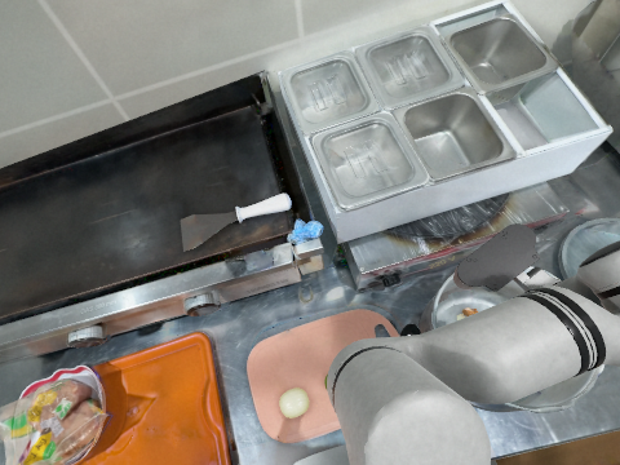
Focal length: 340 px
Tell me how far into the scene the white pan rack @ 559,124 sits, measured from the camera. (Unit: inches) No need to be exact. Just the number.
30
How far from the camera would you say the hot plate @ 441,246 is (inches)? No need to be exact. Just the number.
29
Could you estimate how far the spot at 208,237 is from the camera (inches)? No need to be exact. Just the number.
26
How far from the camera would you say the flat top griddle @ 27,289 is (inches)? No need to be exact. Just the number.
26
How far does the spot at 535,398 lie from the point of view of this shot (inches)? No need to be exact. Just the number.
27
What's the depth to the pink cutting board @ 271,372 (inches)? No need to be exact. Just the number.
30
